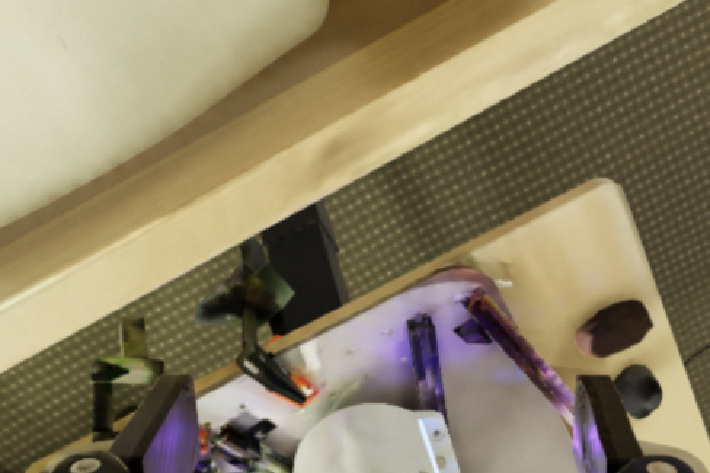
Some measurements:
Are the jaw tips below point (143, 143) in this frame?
yes

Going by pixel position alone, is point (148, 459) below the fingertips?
yes

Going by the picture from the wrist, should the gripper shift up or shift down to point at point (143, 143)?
up

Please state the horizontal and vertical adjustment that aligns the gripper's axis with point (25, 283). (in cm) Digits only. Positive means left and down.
[10.4, -1.7]

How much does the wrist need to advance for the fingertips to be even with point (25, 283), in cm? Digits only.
3.5

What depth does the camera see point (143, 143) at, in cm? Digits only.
24.0

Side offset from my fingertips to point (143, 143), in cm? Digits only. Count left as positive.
7.5

